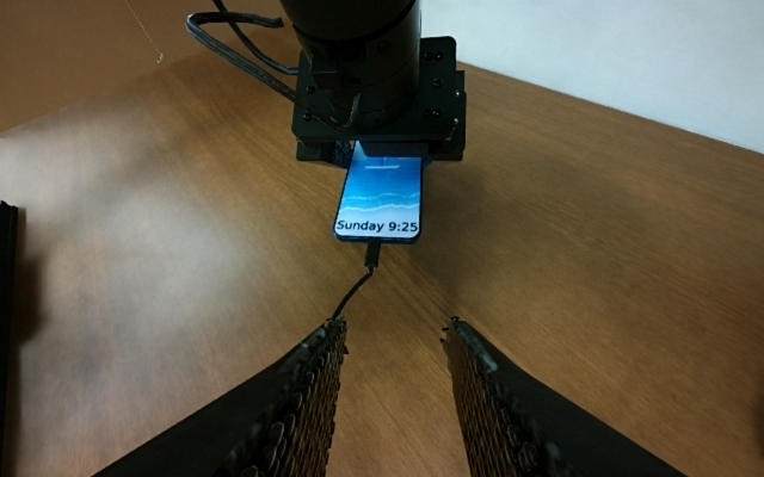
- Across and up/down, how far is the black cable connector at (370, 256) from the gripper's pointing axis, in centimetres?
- Move the gripper 2.0 cm left and 1.4 cm down.
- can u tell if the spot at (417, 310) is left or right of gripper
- My answer: right.
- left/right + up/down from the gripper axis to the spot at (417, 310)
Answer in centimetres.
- Aligning the claw with the spot at (417, 310) in the gripper's own frame takes 2.1 cm right and 7.4 cm down.
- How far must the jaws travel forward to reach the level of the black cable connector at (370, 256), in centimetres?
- Roughly 9.1 cm.
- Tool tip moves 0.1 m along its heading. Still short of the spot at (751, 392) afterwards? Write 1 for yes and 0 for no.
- 0
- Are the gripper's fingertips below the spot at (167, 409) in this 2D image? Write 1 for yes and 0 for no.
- 0.
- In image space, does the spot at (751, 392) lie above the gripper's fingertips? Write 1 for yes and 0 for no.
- 0.
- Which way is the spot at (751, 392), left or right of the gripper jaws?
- Right, judging by the image.
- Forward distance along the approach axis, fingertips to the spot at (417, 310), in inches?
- Close to 4.0 in.
